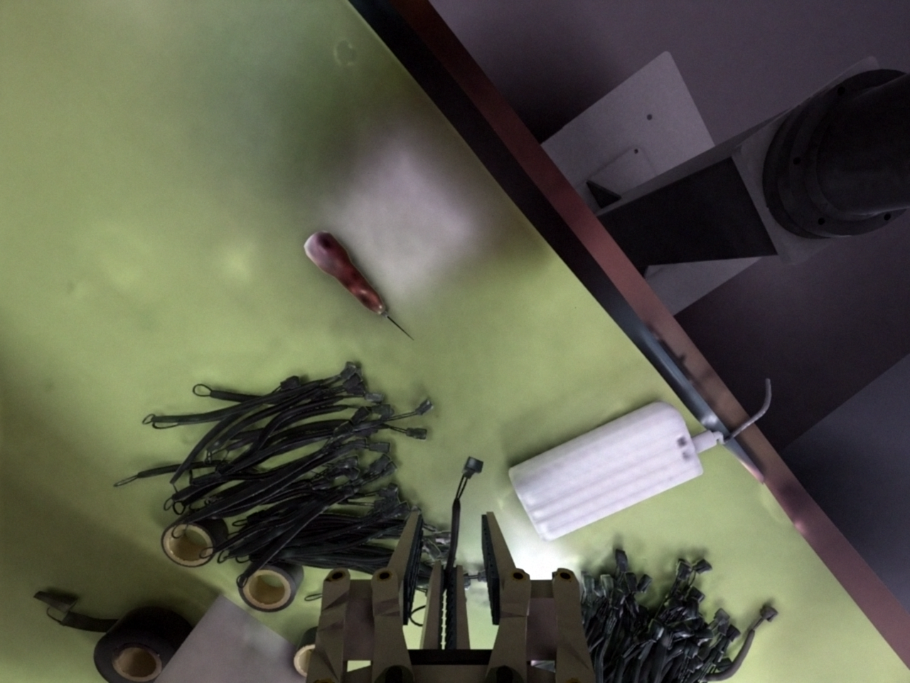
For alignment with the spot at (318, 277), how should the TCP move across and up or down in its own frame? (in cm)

The gripper should go 11 cm left and 17 cm up.

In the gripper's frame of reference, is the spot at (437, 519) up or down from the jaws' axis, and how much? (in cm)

It's 5 cm down.

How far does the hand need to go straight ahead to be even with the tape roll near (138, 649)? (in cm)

15 cm from the fingertips.

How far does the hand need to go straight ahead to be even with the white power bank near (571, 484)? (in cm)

8 cm from the fingertips.

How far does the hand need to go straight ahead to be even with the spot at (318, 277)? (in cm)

6 cm from the fingertips.

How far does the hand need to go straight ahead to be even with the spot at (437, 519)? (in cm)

12 cm from the fingertips.

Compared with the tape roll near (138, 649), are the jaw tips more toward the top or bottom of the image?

The jaw tips are closer to the top edge than the tape roll near (138, 649).

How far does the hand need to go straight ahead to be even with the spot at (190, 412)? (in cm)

9 cm from the fingertips.

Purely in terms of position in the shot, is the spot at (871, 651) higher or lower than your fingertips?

In the shot, the spot at (871, 651) appears lower than the fingertips.

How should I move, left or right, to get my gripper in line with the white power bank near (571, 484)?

Right for the white power bank near (571, 484).

